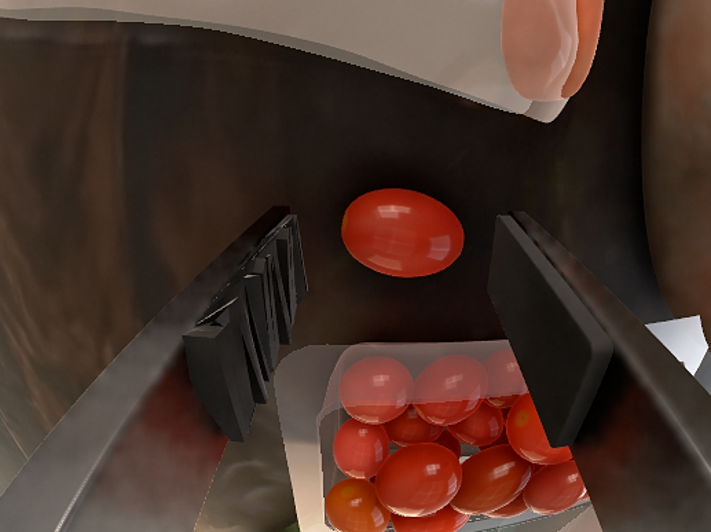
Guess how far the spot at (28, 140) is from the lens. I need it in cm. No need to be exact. Roughly 9 centimeters.
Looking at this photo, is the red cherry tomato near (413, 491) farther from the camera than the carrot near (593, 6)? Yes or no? yes
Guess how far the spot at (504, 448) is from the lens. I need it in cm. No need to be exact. Somewhere near 11 centimeters.
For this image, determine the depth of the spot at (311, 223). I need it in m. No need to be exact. 0.11 meters.
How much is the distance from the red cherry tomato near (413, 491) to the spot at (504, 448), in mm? Looks like 36 millimeters.
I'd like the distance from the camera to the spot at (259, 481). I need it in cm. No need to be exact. That's 17 centimeters.
